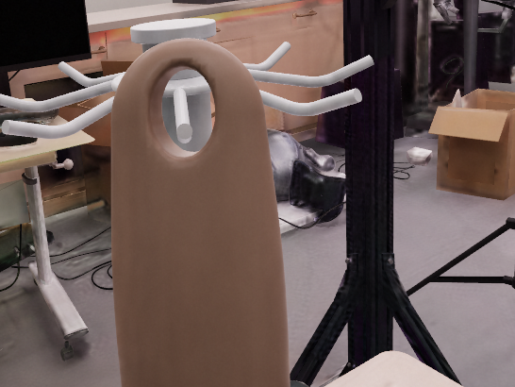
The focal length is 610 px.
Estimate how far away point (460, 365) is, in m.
1.58
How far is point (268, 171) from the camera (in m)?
0.08
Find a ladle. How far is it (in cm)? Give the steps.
Location: (213, 337)
Opposite edges: (115, 323), (287, 312)
Size in pixels = sqrt((287 - 115)^2 + (323 - 312)^2) = 172 px
Real size: about 2.3 cm
Distance = focal length * real size / size in pixels = 610 * 2.3 / 172 = 8.2 cm
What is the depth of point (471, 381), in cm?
152.1
